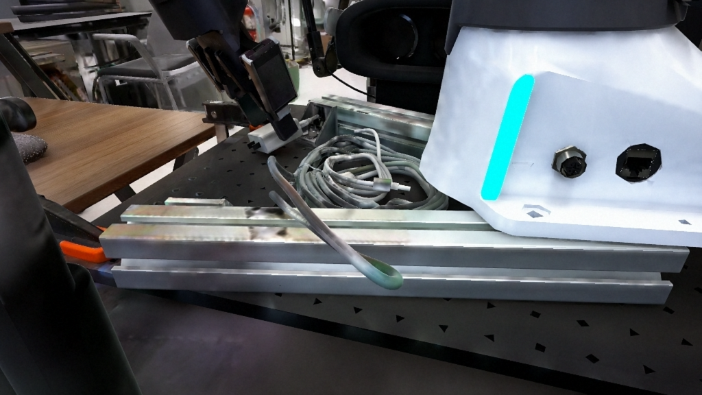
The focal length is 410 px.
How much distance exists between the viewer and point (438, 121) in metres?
0.289

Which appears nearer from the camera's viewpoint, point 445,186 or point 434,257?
point 434,257

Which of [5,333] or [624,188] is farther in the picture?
[624,188]

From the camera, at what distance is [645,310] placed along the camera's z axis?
0.783 ft

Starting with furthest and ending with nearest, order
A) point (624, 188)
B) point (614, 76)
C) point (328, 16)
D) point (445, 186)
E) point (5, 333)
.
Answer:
point (328, 16), point (445, 186), point (624, 188), point (614, 76), point (5, 333)

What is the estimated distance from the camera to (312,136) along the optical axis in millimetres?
476

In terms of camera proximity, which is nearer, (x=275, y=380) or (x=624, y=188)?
(x=275, y=380)

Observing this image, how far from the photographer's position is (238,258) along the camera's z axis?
24.0 cm

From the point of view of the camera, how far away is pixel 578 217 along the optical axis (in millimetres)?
230

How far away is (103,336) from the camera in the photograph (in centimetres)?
11.8

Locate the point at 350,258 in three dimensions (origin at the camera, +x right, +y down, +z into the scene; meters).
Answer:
(0.000, 0.024, 0.156)

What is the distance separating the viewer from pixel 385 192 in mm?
345

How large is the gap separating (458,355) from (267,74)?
0.259 m

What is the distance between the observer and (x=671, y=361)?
0.207 meters

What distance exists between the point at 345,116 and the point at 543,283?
0.979ft

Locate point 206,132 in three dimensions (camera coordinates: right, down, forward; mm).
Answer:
(-205, -92, 574)

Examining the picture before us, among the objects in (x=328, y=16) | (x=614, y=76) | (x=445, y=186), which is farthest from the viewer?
(x=328, y=16)

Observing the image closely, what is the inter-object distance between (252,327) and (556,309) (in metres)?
0.181

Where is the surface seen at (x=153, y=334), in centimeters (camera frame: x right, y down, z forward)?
(-11.7, 8.1, 24.0)

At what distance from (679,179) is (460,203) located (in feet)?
0.504

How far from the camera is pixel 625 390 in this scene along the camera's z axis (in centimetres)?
19.7

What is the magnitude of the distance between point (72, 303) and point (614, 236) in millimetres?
248

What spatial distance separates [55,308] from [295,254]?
0.141 meters
